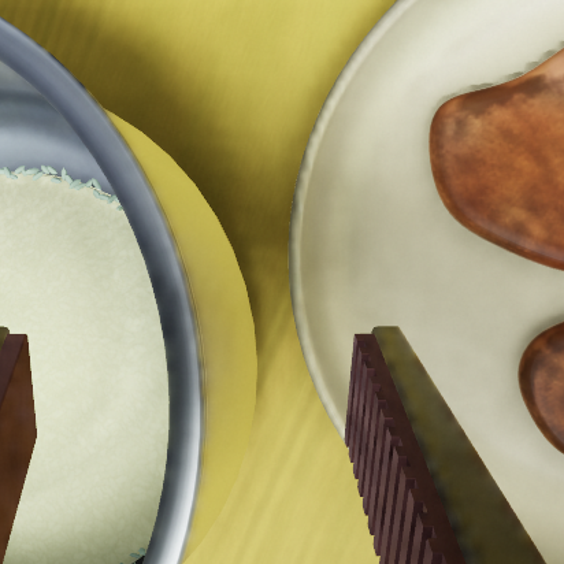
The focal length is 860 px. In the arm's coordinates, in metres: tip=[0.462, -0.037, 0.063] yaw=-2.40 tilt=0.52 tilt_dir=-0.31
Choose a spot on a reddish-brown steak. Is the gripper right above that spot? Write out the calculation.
Reddish-brown steak: pixel (552, 174)
Spot straight below the gripper: (306, 333)
Offset right in the image ≈ 0.071 m
Offset up in the image ≈ 0.048 m
Image right, in the arm's axes = (cos(yaw), sin(yaw)) = (cos(-2.40), sin(-2.40)) = (-0.737, -0.675)
Image up, in the arm's axes = (-sin(yaw), cos(yaw)) = (0.675, -0.737)
Move = offset right × image right + offset up × image up = 0.071 × (-0.737, -0.675) + 0.048 × (0.675, -0.737) = (-0.020, -0.083) m
Target = tip + move = (0.462, -0.037) + (-0.020, -0.083) = (0.442, -0.120) m
Length of the move = √((-0.020)² + (-0.083)²) = 0.085 m
Lined up (within 0.02 m)? 0.085 ≥ 0.02, so no
